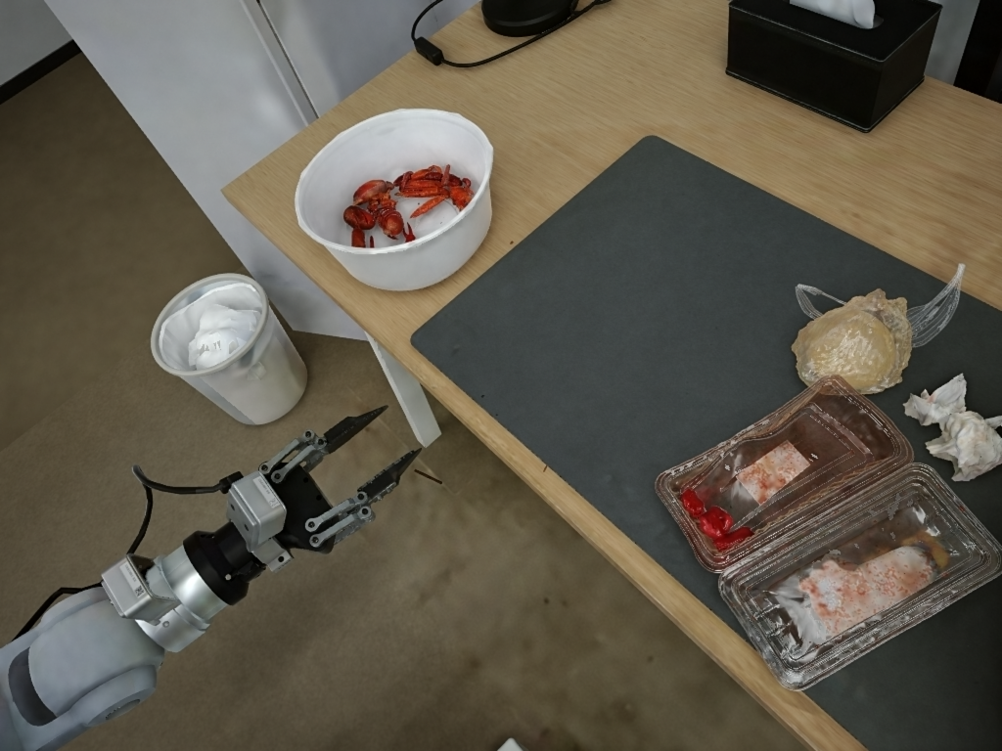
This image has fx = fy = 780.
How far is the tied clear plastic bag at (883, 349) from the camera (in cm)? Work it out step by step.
Physical size ≈ 8.9 cm
Edges: (876, 289), (888, 387)
Size in pixels = √((888 - 876)² + (387 - 289)²) = 99 px
Depth = focal length · physical size / size in pixels = 780 · 8.9 / 99 = 70.1 cm
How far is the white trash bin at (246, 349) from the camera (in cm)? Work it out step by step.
Physical size ≈ 34.4 cm
Edges: (172, 298), (304, 390)
Size in pixels = √((304 - 172)² + (390 - 298)²) = 161 px
Depth = focal length · physical size / size in pixels = 780 · 34.4 / 161 = 166.7 cm
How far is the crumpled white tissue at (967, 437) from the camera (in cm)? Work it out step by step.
Physical size ≈ 8.0 cm
Edges: (938, 389), (988, 471)
Size in pixels = √((988 - 938)² + (471 - 389)²) = 96 px
Depth = focal length · physical size / size in pixels = 780 · 8.0 / 96 = 65.0 cm
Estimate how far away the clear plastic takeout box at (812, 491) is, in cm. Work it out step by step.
Physical size ≈ 20.1 cm
Edges: (766, 415), (898, 634)
Size in pixels = √((898 - 766)² + (634 - 415)²) = 256 px
Depth = focal length · physical size / size in pixels = 780 · 20.1 / 256 = 61.2 cm
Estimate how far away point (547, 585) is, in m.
1.446
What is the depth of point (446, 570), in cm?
150.4
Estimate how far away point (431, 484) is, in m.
1.612
